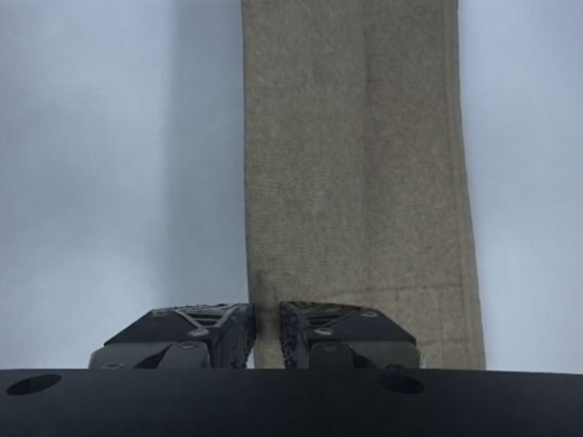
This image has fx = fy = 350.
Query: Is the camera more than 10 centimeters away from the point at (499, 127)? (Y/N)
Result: Y
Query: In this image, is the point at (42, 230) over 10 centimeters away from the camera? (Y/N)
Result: Y
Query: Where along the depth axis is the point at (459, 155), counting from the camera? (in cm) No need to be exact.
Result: 24 centimeters
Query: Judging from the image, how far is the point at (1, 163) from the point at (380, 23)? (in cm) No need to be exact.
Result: 26 centimeters
